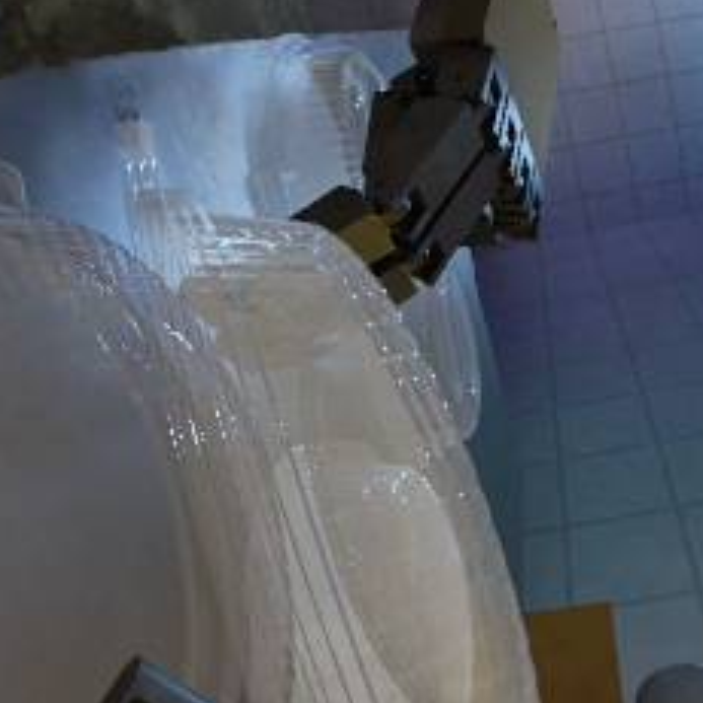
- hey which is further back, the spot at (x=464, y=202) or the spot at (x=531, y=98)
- The spot at (x=531, y=98)
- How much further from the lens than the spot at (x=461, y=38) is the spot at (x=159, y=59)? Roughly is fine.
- 3 inches
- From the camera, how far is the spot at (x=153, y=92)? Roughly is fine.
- 13 inches
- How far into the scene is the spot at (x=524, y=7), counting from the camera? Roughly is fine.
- 12 inches
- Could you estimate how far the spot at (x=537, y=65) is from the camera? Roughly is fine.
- 13 inches
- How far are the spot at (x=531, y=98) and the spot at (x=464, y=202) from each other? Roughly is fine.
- 4 inches
